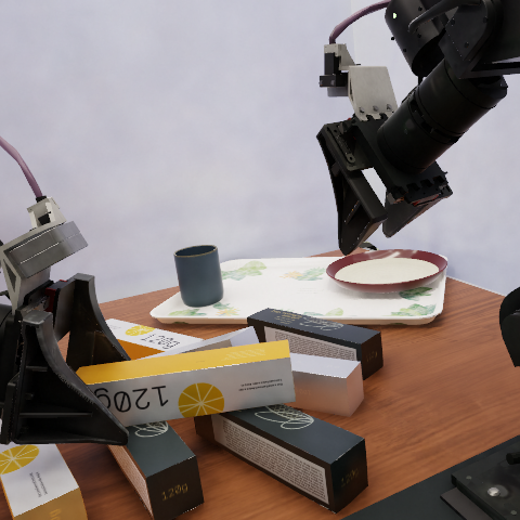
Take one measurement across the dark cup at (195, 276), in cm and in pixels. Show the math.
Physical size ≈ 6.8 cm
Opposite edges: (177, 280), (220, 273)
Size in pixels = √((220 − 177)² + (280 − 273)²) = 44 px
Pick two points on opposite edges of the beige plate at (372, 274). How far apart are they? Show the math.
Physical size ≈ 19.8 cm
Opposite edges: (326, 270), (442, 270)
Size in pixels = 442 − 326 = 116 px
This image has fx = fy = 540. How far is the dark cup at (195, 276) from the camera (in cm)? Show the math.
Distance = focal length × physical size / size in pixels = 540 × 6.8 / 44 = 83.5 cm
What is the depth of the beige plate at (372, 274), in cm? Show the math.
Distance = focal length × physical size / size in pixels = 540 × 19.8 / 116 = 92.2 cm
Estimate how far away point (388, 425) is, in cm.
50.3
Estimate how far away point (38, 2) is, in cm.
85.6
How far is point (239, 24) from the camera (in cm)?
101.1
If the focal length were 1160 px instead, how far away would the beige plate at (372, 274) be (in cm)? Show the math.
Distance = focal length × physical size / size in pixels = 1160 × 19.8 / 116 = 198.0 cm
